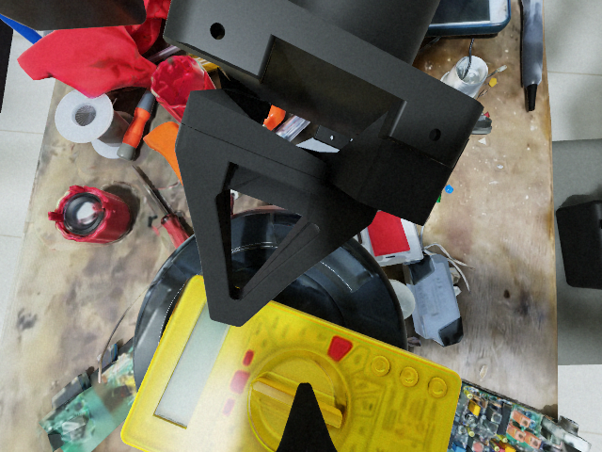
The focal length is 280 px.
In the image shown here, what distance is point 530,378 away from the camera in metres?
0.243

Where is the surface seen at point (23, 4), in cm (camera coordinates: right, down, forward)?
(-8.2, -6.5, 8.1)

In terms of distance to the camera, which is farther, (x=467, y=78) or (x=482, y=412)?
(x=467, y=78)

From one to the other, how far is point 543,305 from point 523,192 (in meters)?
0.105

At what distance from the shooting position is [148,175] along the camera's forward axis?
28.4 centimetres

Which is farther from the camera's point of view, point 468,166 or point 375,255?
point 468,166

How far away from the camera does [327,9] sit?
6.8 centimetres

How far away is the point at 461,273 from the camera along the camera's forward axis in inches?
9.98

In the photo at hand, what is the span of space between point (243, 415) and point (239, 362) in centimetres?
2.1

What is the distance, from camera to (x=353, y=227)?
0.307 feet

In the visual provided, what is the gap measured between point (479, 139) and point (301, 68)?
28.1 centimetres

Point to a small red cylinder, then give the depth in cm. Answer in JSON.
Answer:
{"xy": [99, 206], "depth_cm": 24.3}

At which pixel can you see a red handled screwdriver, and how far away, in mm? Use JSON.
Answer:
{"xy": [182, 235], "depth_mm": 259}

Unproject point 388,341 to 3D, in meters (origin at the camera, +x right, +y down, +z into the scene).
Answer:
(0.046, 0.061, 0.146)

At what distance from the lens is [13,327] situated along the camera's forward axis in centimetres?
26.9

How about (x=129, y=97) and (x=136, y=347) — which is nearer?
(x=136, y=347)

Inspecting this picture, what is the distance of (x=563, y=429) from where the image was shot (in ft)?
0.706

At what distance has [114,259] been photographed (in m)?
0.274

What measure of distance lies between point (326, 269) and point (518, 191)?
0.232 metres
